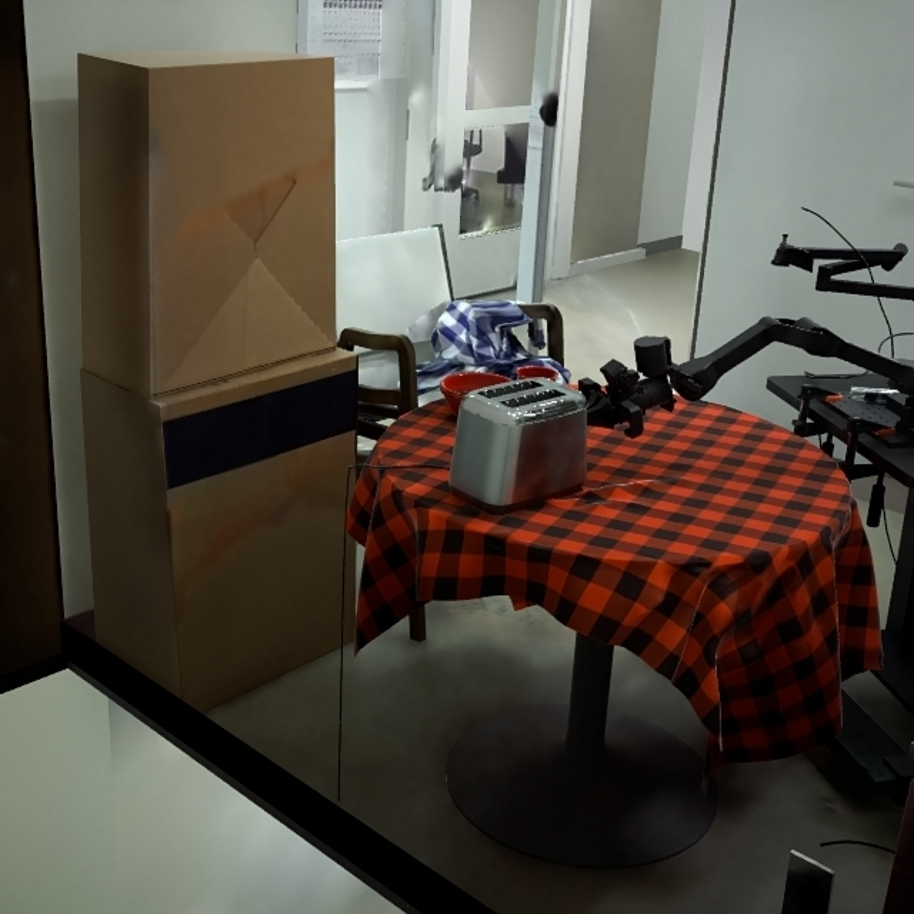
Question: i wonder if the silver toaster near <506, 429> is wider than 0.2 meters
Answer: Yes

